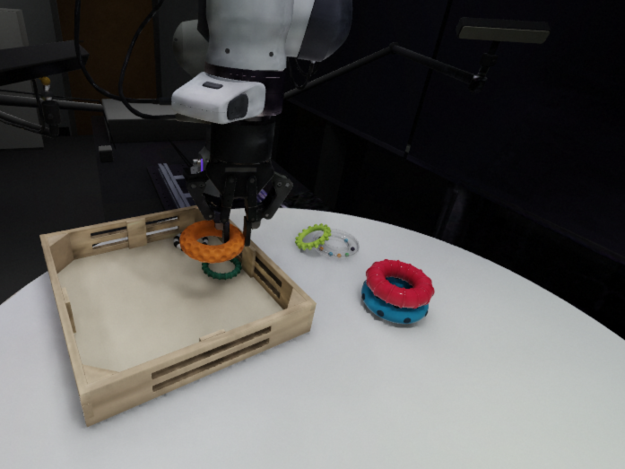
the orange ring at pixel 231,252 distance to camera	48.2 cm
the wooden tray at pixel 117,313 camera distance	47.3 cm
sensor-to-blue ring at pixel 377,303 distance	56.3 cm
